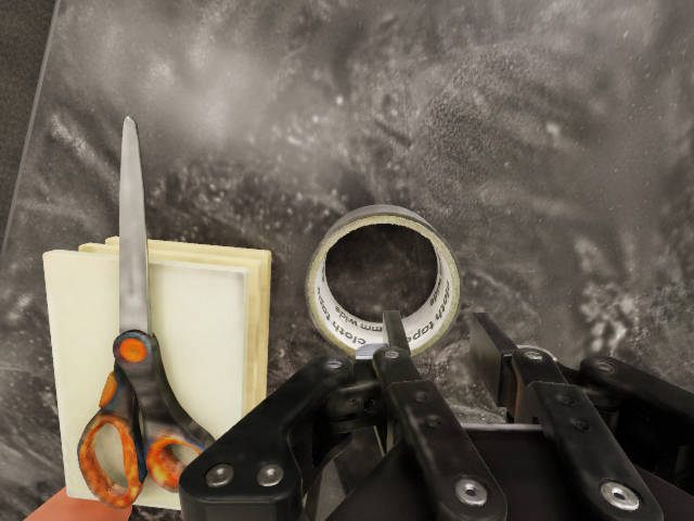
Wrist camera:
Is the surface at (672, 473) more remote from the camera than the surface at (619, 103)? True or false?

false

Is the surface at (472, 492) more remote from the camera than the tape roll near (341, 332)? True or false?

false

Is the surface at (621, 417) more remote from the camera than the surface at (373, 149)? True or false?

false

Is the surface at (672, 111) more remote from the camera than the surface at (231, 431)? True or false?

true

